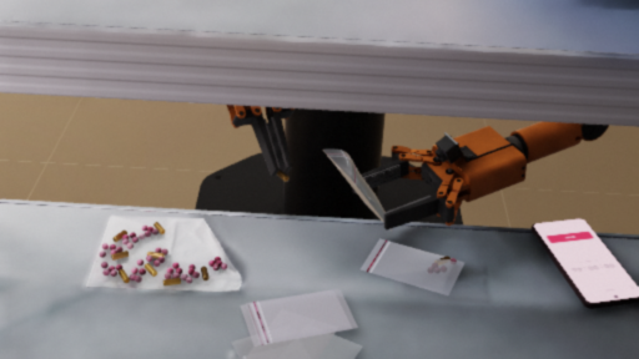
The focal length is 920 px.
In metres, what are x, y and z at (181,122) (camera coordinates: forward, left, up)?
(2.650, 0.396, 0.163)

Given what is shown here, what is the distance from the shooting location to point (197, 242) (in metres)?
1.111

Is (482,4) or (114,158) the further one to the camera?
(114,158)

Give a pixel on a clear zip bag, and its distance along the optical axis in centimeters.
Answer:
(336, 155), 105.4 centimeters

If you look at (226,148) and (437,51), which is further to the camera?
(226,148)

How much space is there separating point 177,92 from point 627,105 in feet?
0.999

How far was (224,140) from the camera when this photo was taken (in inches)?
101.47

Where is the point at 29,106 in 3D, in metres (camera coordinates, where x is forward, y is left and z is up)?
(2.696, 0.848, 0.213)

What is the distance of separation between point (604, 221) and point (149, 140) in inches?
48.55

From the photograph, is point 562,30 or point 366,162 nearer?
point 562,30

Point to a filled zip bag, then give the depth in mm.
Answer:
(386,252), 1110 mm

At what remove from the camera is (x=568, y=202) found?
238.0 cm

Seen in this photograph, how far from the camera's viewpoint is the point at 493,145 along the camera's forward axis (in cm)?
112.5

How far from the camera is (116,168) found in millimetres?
2432

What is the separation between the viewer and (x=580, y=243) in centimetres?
112.6

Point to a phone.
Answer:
[569, 239]

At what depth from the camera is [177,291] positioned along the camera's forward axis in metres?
1.037

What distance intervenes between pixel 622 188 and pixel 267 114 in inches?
63.77

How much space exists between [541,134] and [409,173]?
169mm

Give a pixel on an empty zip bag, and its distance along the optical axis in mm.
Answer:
[300,311], 1006 mm

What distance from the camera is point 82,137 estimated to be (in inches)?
100.75
